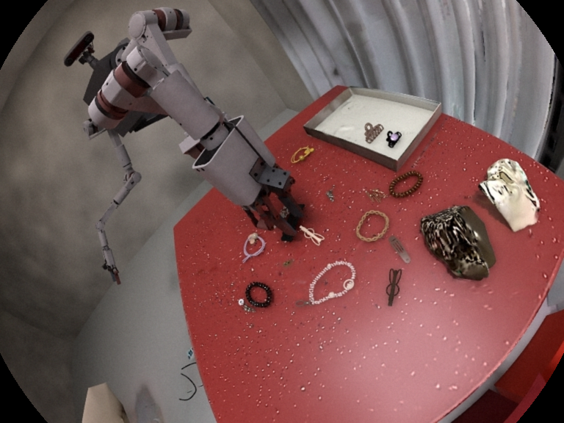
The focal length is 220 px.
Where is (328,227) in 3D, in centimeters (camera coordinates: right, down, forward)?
(8.4, 2.8, 38.4)

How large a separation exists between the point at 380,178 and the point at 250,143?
257 millimetres

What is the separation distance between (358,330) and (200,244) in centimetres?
44.8

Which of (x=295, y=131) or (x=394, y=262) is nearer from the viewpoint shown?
(x=394, y=262)

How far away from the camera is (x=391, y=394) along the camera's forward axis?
185mm

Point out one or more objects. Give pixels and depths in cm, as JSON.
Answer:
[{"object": "brown coil hair tie", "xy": [413, 188], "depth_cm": 32.4}, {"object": "black-spotted white scrunchie", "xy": [498, 189], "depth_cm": 20.3}, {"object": "white bead strap", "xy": [330, 295], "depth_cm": 30.6}, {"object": "tan braided hair tie", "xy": [387, 226], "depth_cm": 32.0}, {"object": "leopard print scrunchie", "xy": [468, 258], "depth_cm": 19.8}]

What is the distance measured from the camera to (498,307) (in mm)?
164

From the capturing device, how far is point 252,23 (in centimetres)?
124.0

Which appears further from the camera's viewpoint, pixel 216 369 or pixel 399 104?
pixel 399 104

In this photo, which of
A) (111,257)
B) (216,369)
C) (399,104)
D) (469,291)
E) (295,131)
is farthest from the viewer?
(111,257)

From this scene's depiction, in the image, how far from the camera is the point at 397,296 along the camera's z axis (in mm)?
259

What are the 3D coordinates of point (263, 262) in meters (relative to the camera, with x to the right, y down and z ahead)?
(-0.037, 0.100, 0.417)

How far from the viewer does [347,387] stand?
21.9 cm

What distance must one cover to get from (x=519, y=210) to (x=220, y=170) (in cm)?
42.4

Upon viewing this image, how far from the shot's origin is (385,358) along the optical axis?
0.219 meters

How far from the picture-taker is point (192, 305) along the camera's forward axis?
0.450 meters

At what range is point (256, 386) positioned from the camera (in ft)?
0.908

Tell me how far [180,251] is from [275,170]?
0.470m
